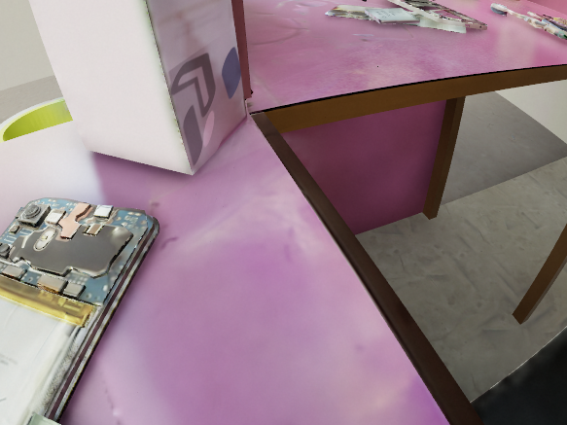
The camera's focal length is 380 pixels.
> Given the phone back cover at pixel (359, 15) and pixel (178, 224), return the one farther from the camera.
phone back cover at pixel (359, 15)
> Can you tell how far the printed cardboard box at pixel (151, 101) is from the camera (centimetres)? Just the number.
15.1
> Work out whether the phone battery at pixel (388, 17) or pixel (224, 335) is the more distant one.
phone battery at pixel (388, 17)
> Report the depth value at pixel (271, 36). [centimetres] Just the number.
34.5
> What's the depth to pixel (174, 11) (centimetres)? Just the number.
13.3
> Is the gap between the camera and pixel (480, 328) smaller than 43 centimetres?
No.
